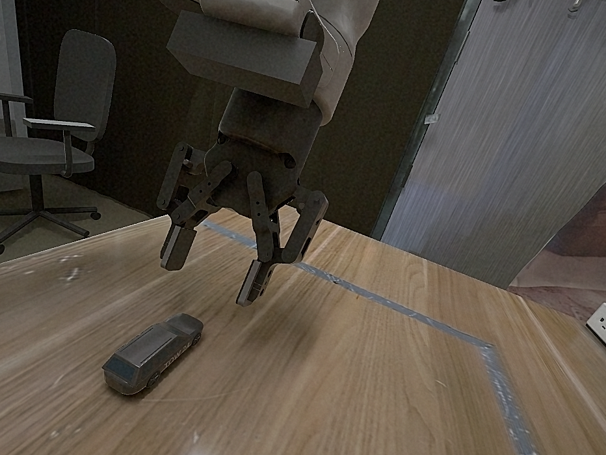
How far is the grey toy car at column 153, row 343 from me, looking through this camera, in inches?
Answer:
roughly 7.8 inches
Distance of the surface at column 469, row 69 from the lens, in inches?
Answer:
roughly 55.4 inches
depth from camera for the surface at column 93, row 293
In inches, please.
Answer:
roughly 10.1 inches
